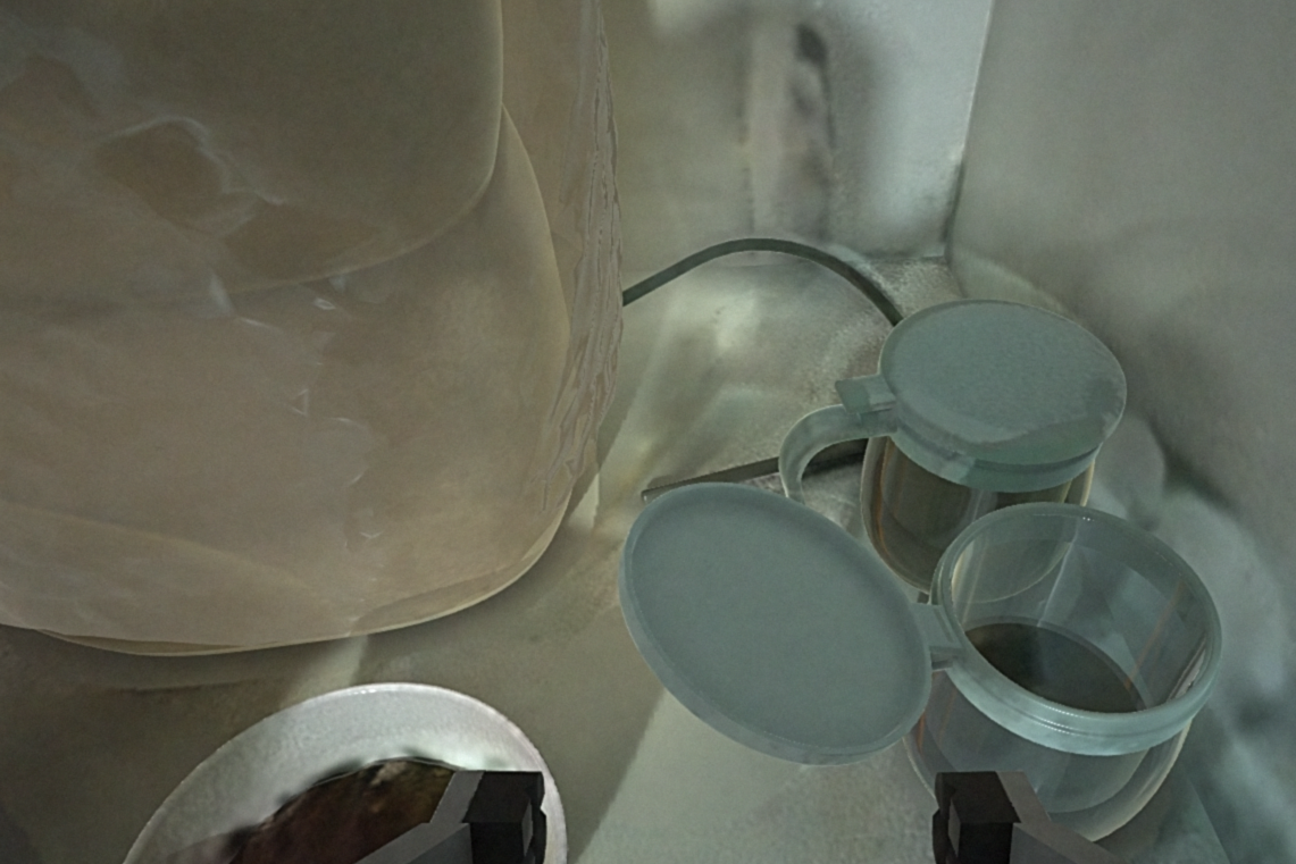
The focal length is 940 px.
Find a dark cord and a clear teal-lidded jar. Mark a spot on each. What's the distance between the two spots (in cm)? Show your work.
Dark cord: pixel (844, 273), depth ≈ 50.0 cm
Clear teal-lidded jar: pixel (1063, 605), depth ≈ 32.5 cm
Difference across the image ≈ 16.2 cm
Depth difference = 50.0 − 32.5 = 17.5 cm
Distance = √(difference across the image² + depth difference²) = √(16.2² + 17.5²) = 23.8 cm
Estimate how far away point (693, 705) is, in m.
0.21
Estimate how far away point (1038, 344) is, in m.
0.34
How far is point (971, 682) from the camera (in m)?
0.26
